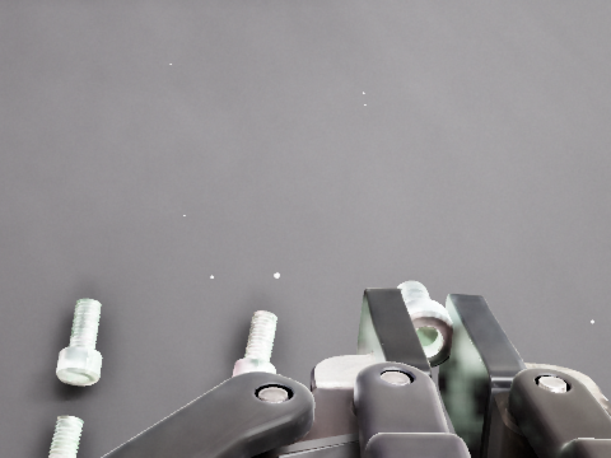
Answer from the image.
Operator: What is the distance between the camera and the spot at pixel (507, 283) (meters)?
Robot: I'd estimate 0.264 m.
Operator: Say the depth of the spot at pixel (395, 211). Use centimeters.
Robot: About 27.1 cm.
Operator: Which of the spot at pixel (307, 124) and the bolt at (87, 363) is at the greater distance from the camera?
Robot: The farther one is the spot at pixel (307, 124).
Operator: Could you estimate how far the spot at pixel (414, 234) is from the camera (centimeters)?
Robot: Close to 26.8 cm.
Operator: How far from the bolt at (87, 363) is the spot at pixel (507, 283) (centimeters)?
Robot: Approximately 13.2 cm.
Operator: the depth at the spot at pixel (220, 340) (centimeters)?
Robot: I'd say 25.0 cm.
